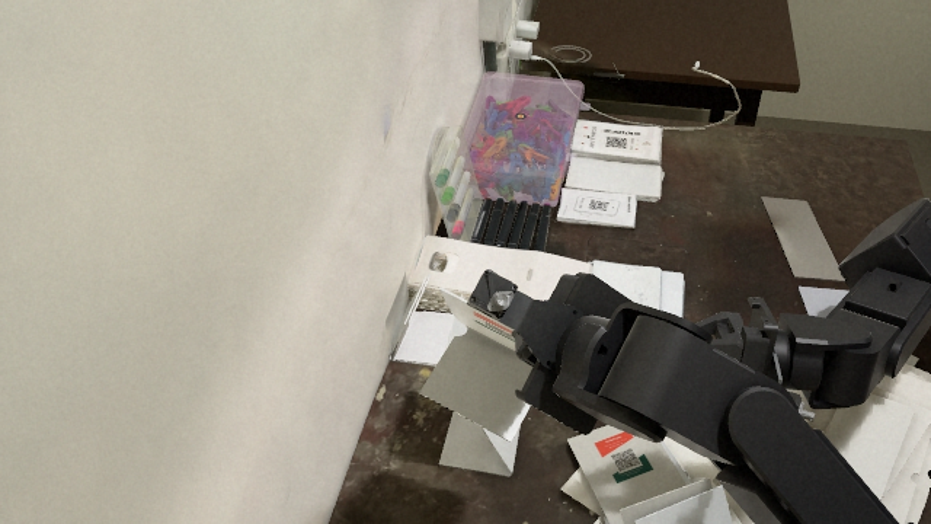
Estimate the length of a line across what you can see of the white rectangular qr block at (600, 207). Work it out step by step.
True span ≈ 12.3 cm
Endpoints: (560, 203), (635, 212)
Span in pixels = sqrt((635 - 560)^2 + (212 - 203)^2) = 76 px
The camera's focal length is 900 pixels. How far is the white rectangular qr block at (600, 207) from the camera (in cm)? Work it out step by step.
Distance = focal length * true span / span in pixels = 900 * 12.3 / 76 = 145.7 cm
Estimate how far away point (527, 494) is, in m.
1.061
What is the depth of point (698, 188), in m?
1.525
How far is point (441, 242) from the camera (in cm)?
135.7
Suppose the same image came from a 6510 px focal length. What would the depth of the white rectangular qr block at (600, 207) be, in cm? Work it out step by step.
Distance = focal length * true span / span in pixels = 6510 * 12.3 / 76 = 1053.6 cm
